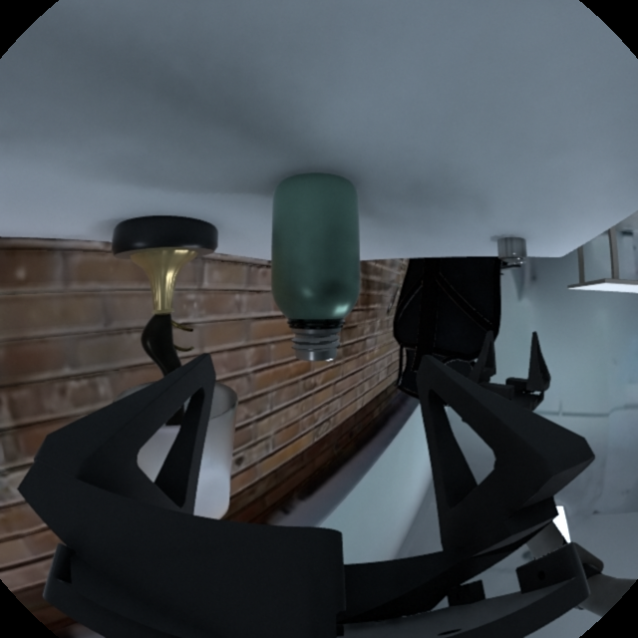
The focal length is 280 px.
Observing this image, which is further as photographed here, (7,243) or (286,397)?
(286,397)

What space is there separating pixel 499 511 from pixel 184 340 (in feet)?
1.637

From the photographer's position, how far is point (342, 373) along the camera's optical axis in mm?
975

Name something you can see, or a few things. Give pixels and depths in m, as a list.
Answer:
- table lamp (180, 242): 0.260 m

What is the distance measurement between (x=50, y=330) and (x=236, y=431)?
0.425 meters

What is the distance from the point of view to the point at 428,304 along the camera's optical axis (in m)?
0.860

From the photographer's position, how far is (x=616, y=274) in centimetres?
83.3

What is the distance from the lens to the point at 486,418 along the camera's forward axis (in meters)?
0.065

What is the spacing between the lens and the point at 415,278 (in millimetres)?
1015

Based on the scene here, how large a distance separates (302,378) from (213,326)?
0.341 meters

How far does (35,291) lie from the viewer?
0.242 meters

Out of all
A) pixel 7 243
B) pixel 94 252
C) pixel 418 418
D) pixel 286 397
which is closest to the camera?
pixel 7 243

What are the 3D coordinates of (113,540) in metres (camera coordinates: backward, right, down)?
(-0.029, -0.036, 0.039)

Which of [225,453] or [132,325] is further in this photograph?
[132,325]

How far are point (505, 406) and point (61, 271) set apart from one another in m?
0.464

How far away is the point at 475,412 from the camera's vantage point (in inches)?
2.81

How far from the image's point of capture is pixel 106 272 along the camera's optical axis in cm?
33.3

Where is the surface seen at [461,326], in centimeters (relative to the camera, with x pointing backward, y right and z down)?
(-77.3, 42.3, 2.2)
